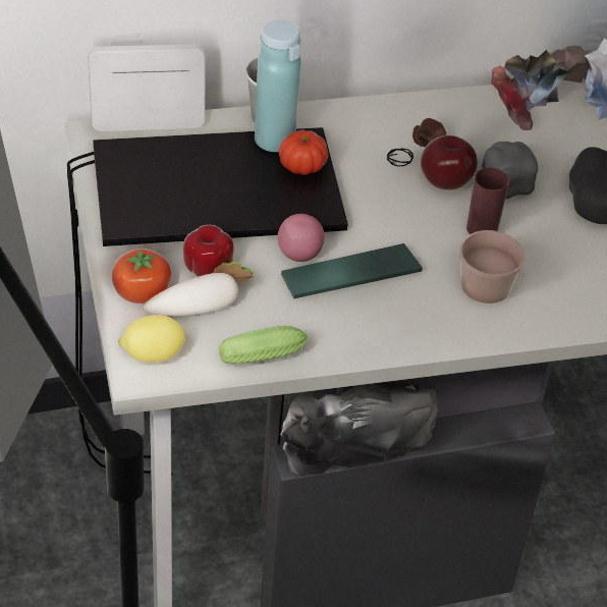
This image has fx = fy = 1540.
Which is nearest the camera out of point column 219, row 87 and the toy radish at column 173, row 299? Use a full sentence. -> Of the toy radish at column 173, row 299 and point column 219, row 87, the one nearer the lens is the toy radish at column 173, row 299.
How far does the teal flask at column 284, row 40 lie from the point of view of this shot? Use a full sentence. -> The depth of the teal flask at column 284, row 40 is 2.27 m.
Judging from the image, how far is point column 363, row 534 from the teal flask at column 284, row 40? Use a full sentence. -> Measured point to point, point column 363, row 534 and the teal flask at column 284, row 40 are 0.81 m apart.
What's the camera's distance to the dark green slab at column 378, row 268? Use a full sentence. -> The depth of the dark green slab at column 378, row 268 is 2.25 m.
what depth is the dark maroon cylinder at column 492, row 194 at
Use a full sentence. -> Seen from the camera, the dark maroon cylinder at column 492, row 194 lies at a depth of 2.25 m.
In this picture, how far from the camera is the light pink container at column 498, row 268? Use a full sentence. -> Relative to the camera, the light pink container at column 498, row 268 sits at a depth of 2.22 m.
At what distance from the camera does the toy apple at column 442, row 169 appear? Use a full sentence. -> Looking through the camera, the toy apple at column 442, row 169 is about 2.35 m away.
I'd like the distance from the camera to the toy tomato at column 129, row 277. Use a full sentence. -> In this image, the depth of the toy tomato at column 129, row 277 is roughly 2.15 m.
